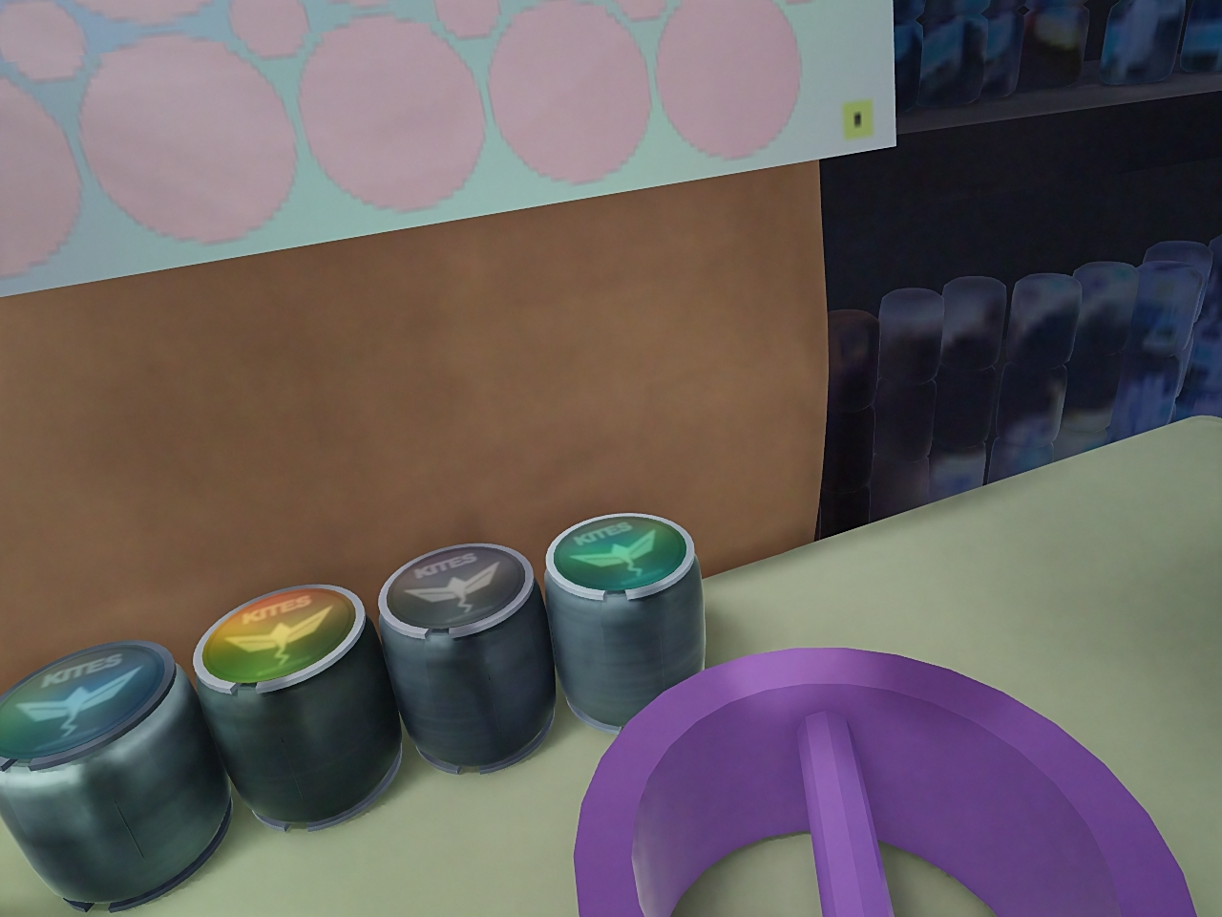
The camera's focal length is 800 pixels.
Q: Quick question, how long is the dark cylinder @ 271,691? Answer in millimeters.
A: 82 mm.
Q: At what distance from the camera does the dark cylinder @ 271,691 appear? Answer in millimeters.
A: 245 mm.
